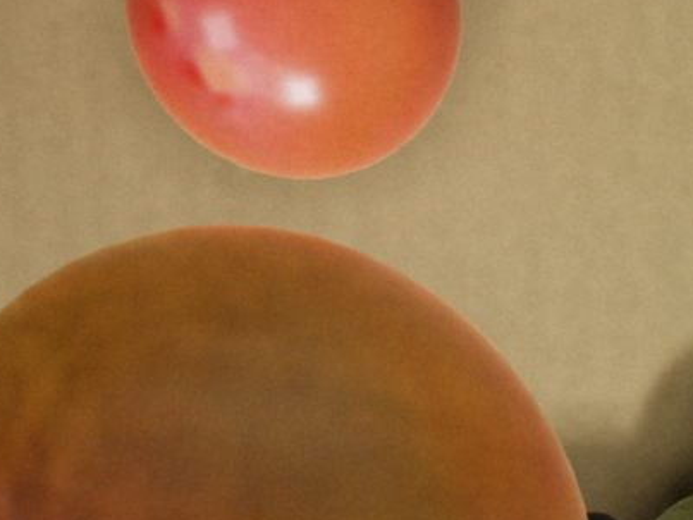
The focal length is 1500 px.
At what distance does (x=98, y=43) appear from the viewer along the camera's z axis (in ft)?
0.834

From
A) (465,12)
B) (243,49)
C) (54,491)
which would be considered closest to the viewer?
(54,491)

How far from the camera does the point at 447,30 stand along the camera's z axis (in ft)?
0.716

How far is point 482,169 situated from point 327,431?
6.96 inches

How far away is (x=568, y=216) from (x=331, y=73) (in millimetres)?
68

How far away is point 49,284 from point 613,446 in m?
0.188

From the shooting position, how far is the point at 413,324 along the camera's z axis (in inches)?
3.68

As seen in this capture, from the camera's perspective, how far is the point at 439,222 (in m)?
0.260

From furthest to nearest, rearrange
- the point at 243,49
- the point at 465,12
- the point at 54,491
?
the point at 465,12
the point at 243,49
the point at 54,491

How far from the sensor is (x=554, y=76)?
255 mm

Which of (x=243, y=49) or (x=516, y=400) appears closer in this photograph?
(x=516, y=400)

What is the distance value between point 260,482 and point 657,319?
0.190 meters

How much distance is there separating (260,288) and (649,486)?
0.633 feet

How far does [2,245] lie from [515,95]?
0.093 metres

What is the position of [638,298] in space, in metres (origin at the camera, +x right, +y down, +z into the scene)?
(0.051, 0.007, 0.263)

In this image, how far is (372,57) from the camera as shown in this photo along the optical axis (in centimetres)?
21.0

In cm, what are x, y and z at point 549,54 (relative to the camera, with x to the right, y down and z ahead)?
(3.4, -3.5, 25.4)

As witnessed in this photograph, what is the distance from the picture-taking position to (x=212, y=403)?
0.085 m

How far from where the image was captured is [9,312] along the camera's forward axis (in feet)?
0.316

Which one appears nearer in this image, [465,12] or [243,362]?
[243,362]

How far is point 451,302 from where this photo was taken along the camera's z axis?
263 millimetres

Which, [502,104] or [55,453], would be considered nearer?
[55,453]

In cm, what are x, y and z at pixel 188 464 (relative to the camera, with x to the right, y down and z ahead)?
(-0.9, 1.1, 8.3)
